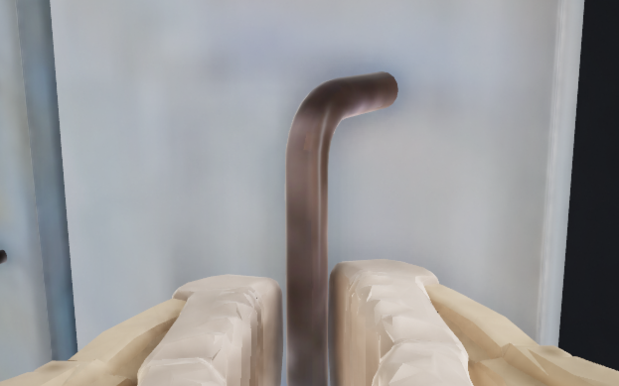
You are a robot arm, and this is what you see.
Seen from the camera, the point at <16, 356> lies at a depth of 32 cm.
From the viewpoint of this photo, the point at <175, 37> is 15 cm away.
The point at <584, 128> is at a depth of 51 cm.
Seen from the camera, of the point at <27, 45> and the point at <68, 194> the further one is the point at <27, 45>.
For the point at <505, 14> versus the point at <24, 319>, the deeper object is the point at <24, 319>.
The actual distance between the point at <505, 14> and the point at <584, 128> is close to 46 cm.
